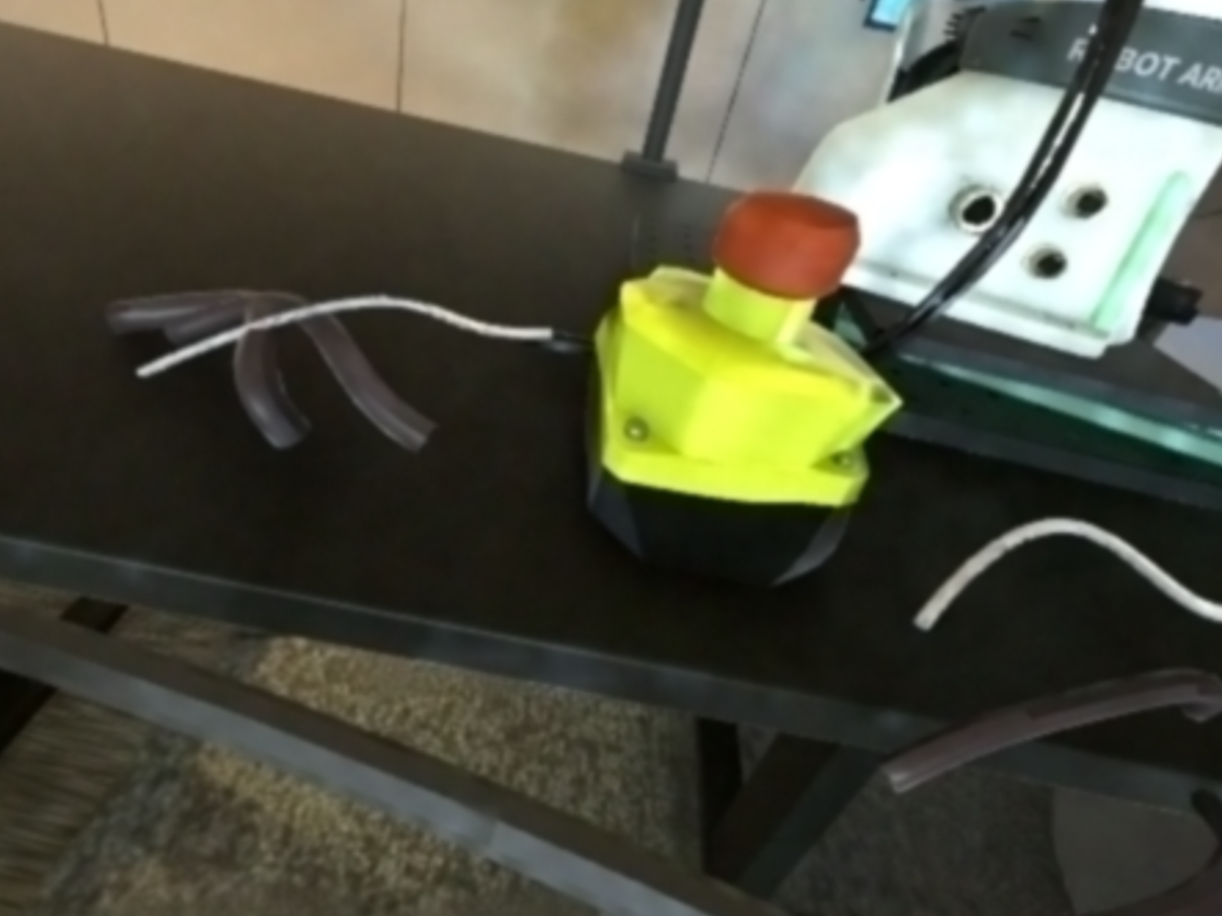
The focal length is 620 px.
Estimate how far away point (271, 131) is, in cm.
50.6
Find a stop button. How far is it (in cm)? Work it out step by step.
Location: (770, 475)
Edge pixels: (705, 573), (786, 190)
Size in pixels = √((786 − 705)² + (573 − 190)²) = 391 px
Actual size ≈ 11.0 cm
Distance from the camera = focal length × actual size ÷ size in pixels = 620 × 11.0 ÷ 391 = 17.4 cm
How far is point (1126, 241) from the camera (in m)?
0.291
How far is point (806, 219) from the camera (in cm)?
15.0
